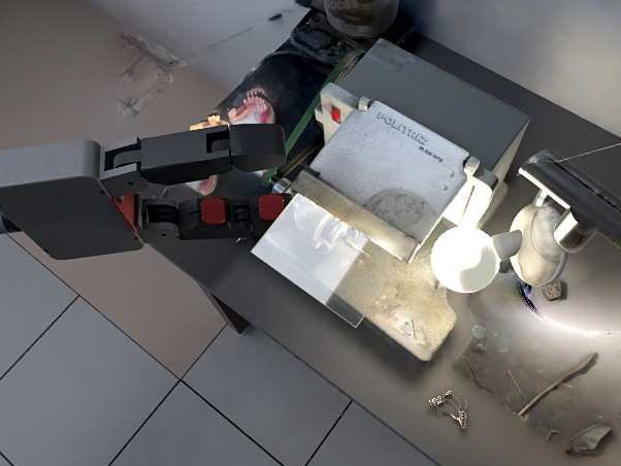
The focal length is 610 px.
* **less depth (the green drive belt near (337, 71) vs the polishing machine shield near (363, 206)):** The polishing machine shield.
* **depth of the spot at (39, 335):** 173.5 centimetres.
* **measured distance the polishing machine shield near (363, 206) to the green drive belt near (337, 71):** 26.6 centimetres.
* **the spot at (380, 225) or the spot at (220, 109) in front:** The spot at (380, 225).
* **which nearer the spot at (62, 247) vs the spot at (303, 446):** The spot at (62, 247).
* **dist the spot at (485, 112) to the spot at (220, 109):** 53.9 centimetres.
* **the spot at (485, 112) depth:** 78.3 centimetres.
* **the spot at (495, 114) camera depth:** 78.0 centimetres.
